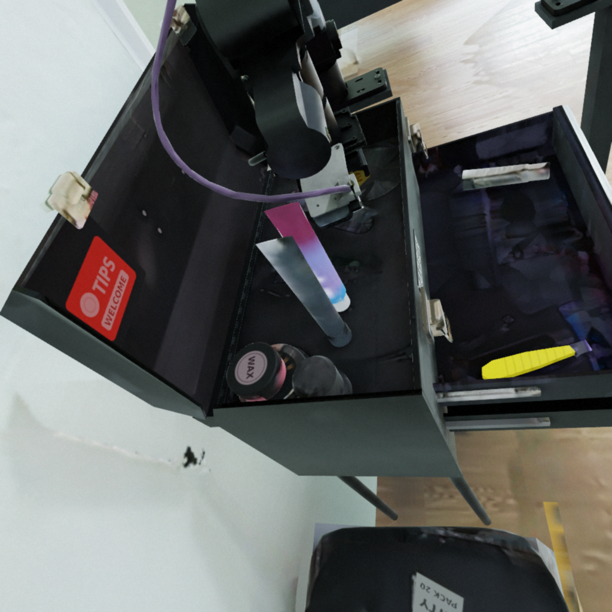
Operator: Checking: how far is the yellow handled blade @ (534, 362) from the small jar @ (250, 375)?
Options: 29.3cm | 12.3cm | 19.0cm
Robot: 29.3cm
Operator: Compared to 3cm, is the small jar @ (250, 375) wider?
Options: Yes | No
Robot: Yes
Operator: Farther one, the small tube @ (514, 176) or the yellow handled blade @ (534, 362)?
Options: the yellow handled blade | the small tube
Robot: the small tube
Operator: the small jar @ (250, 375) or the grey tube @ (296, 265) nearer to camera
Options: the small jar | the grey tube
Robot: the grey tube
